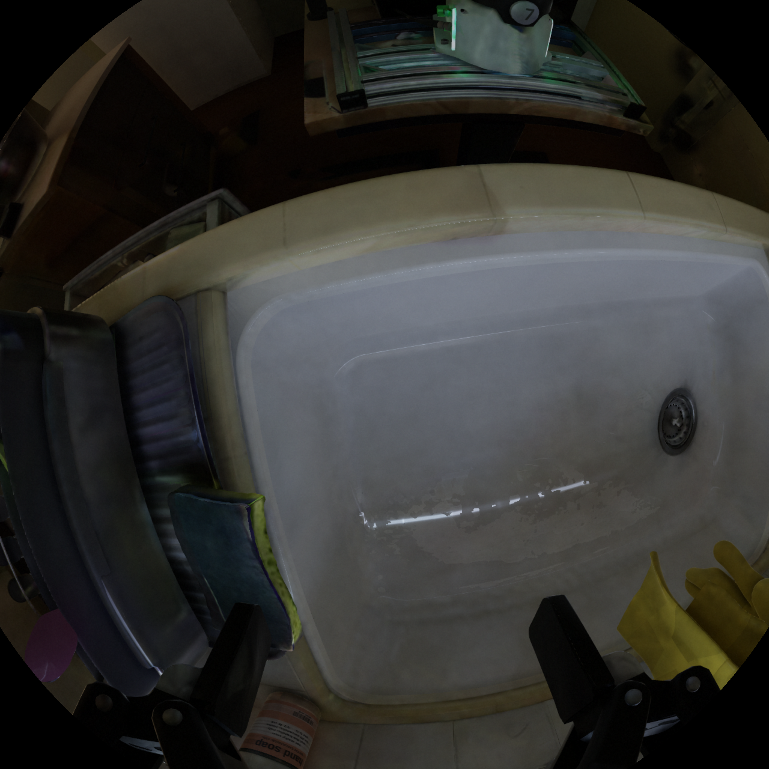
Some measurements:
L/R of the sponge located at x=228, y=556 w.r.t. gripper - left
L/R offset from the gripper to the dish rack located at x=145, y=585 - left: 17.4 cm
gripper translation to the spot at x=268, y=381 - left: 11.5 cm, up: 3.1 cm and forward: 20.8 cm
viewer distance to the dish rack located at x=145, y=585 - 14.2 cm
sideways offset of the spot at x=291, y=525 from fingertips - left: 9.5 cm
Euclidean distance to the spot at x=143, y=477 from fingertips - 22.4 cm
